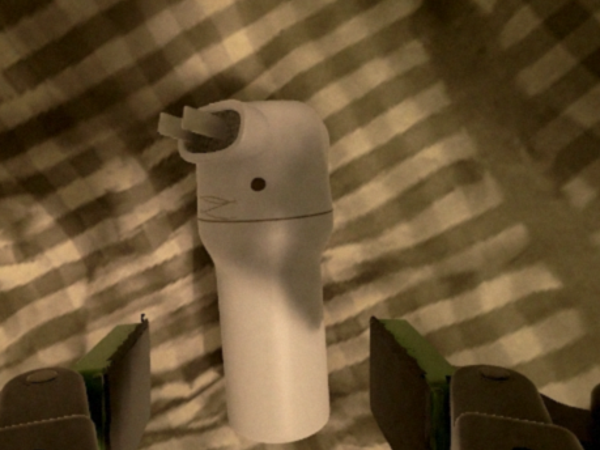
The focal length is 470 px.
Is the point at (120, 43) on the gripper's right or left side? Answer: left
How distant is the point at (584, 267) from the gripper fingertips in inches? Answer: 4.5 inches
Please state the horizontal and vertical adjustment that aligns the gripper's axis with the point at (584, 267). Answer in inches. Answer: 4.2 inches to the right and 0.6 inches up
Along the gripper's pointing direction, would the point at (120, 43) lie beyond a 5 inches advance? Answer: no
